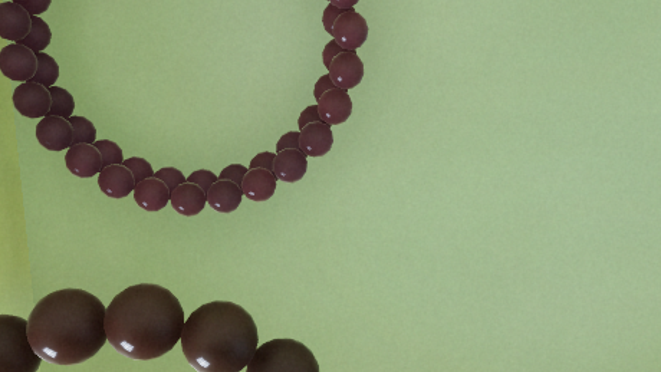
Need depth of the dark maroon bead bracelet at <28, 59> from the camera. 10.6 centimeters.
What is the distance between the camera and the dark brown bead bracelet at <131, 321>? 7.2 centimeters.
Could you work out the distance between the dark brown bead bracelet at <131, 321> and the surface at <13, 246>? 6.4 centimeters or so.
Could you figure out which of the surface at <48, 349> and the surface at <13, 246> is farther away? The farther one is the surface at <13, 246>.
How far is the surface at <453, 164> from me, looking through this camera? 12.0 centimeters, roughly.
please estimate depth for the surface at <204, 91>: About 11.8 centimeters.
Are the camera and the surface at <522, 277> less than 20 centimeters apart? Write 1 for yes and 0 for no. 1
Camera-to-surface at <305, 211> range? 12.2 centimeters.
